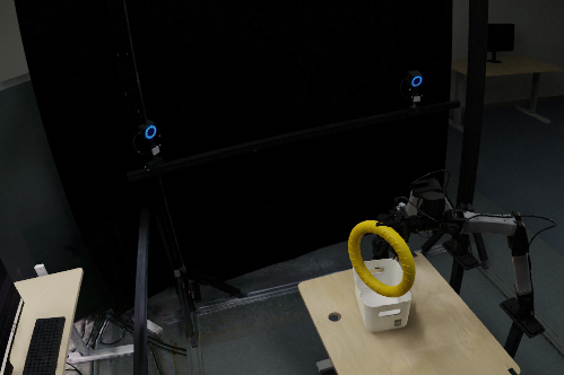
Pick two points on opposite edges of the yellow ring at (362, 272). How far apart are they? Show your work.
Real span ≈ 27.9 cm
Opposite edges: (356, 224), (407, 292)
Span in the image = sqrt((407 - 356)^2 + (292 - 224)^2) = 85 px
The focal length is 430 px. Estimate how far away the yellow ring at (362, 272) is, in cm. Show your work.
Depth = focal length * real span / span in the image = 430 * 27.9 / 85 = 141.1 cm
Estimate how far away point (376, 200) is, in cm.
301.7
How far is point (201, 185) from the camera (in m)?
2.452
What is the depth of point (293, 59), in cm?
234.1
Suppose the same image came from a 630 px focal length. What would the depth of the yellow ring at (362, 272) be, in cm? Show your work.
Depth = focal length * real span / span in the image = 630 * 27.9 / 85 = 206.8 cm
